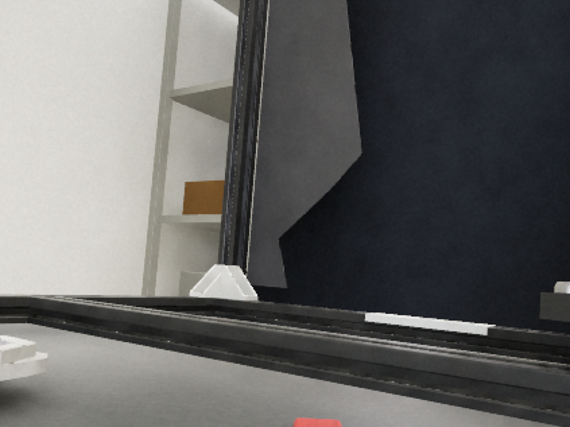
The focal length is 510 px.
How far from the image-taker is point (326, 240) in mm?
481

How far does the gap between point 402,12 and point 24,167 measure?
1315 mm

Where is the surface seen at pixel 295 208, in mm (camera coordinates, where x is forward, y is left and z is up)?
(478, -12, 4)

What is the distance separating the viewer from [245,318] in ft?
1.46

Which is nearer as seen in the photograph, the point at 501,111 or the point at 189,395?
the point at 189,395

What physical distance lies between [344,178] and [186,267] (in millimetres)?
1505

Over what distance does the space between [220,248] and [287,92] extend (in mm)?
162

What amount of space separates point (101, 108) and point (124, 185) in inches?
9.32

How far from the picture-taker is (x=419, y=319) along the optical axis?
344mm

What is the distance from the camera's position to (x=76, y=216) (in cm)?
160.1

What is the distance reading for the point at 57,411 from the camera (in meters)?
0.15

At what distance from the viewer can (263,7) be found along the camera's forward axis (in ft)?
1.74

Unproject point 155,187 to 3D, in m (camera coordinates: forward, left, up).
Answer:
(1.778, 0.414, 0.079)

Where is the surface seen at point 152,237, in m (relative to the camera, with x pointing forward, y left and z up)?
(1.755, 0.420, -0.084)

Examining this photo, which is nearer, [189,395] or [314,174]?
[189,395]

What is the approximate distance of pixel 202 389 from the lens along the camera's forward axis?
0.594 feet

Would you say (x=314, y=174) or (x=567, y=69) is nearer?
(x=567, y=69)

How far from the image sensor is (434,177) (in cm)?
40.8

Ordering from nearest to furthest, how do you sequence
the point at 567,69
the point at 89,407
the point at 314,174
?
the point at 89,407, the point at 567,69, the point at 314,174

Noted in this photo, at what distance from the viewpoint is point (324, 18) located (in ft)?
1.60

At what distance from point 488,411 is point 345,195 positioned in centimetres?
31.3

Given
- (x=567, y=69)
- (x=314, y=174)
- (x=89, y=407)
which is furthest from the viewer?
(x=314, y=174)

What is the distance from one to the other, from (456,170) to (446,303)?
107 millimetres
